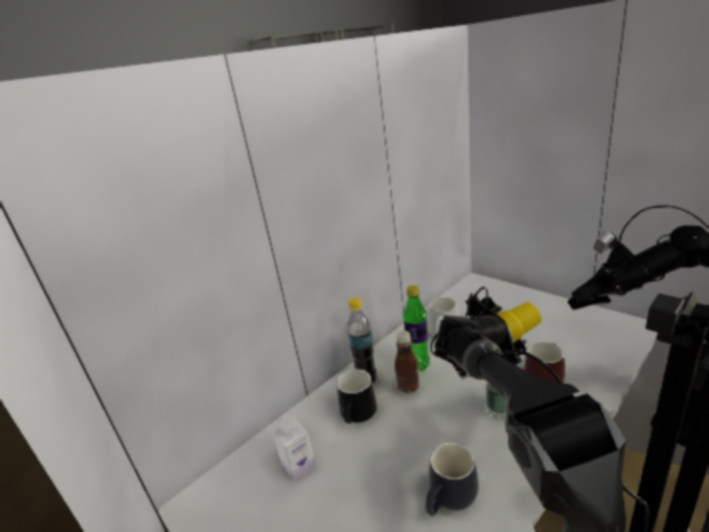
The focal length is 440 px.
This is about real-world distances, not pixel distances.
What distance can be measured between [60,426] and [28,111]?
44.1 centimetres

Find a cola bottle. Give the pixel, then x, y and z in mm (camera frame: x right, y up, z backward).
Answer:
(359, 320), at (12, -131, -1057)

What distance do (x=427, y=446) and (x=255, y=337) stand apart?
1.448ft

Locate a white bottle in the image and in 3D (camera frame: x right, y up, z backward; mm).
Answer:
(302, 455), at (-107, -388, -905)

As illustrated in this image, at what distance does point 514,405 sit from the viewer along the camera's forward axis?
47.7 centimetres

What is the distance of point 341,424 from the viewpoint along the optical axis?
1.031 meters

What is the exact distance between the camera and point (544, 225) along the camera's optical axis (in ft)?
4.442

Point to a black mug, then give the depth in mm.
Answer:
[359, 406], 1004 mm

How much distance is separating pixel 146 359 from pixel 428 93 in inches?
38.04

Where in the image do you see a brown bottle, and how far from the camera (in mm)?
[405, 366], 1051 mm

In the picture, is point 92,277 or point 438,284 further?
point 438,284

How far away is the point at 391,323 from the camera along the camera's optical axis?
1326 millimetres

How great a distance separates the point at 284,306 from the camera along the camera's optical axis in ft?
3.337

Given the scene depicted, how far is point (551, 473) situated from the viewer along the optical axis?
0.421 m

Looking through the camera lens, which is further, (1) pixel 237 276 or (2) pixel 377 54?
(2) pixel 377 54

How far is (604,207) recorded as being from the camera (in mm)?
1214

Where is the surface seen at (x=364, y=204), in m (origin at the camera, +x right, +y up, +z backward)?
(0.027, 0.159, -1.135)

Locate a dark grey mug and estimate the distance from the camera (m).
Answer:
(450,482), 0.771 m

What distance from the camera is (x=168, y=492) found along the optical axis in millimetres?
907

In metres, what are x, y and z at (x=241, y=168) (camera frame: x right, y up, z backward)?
(-0.222, 0.192, -0.865)

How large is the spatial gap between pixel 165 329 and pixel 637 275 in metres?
0.895
